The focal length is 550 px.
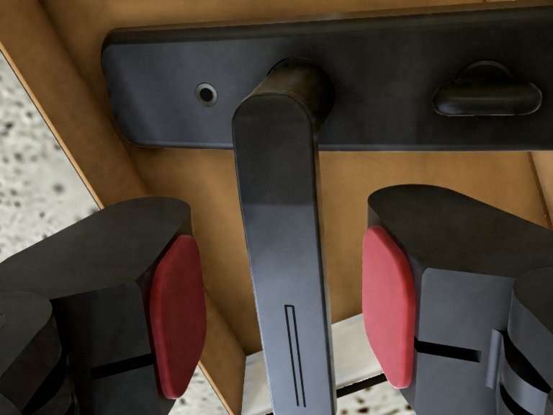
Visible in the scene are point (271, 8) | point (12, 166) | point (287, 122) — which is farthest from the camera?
point (12, 166)

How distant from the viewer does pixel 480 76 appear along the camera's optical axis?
0.150 meters

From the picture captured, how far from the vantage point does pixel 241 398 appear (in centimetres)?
21.7

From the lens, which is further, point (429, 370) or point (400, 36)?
point (400, 36)

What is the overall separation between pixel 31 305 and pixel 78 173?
75 millimetres

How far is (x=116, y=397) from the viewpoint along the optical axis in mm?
117

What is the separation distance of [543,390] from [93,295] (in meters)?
0.083

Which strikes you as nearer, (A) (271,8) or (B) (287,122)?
(B) (287,122)

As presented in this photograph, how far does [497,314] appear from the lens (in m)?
0.108

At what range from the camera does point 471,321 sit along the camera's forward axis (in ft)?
0.361

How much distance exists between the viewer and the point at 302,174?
14.3 cm

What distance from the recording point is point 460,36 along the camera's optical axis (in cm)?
14.8

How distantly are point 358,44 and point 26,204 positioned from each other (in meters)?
0.143

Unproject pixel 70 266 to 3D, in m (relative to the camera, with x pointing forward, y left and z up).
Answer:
(0.117, 0.043, -0.012)

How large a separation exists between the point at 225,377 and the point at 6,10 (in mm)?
144

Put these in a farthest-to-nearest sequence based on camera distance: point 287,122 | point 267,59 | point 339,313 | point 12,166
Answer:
point 339,313
point 12,166
point 267,59
point 287,122

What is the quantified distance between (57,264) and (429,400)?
0.280 ft

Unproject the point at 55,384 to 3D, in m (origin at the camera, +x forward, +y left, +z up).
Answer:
(0.100, 0.040, -0.032)

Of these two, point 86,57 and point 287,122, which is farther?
point 86,57

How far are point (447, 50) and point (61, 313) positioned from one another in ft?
0.383

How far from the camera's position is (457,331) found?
0.112 metres

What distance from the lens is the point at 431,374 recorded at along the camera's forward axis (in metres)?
0.118

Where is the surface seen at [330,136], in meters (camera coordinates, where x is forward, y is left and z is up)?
(0.172, -0.017, 0.022)
